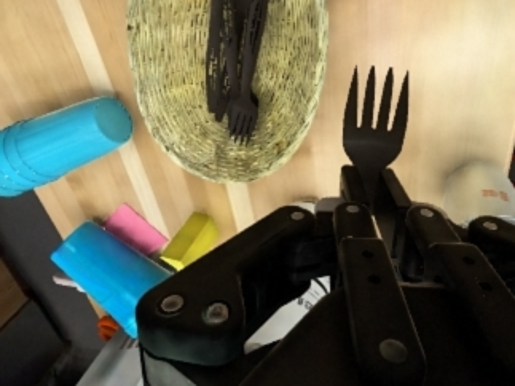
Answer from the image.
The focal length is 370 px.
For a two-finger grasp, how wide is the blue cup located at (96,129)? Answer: ~0.063 m
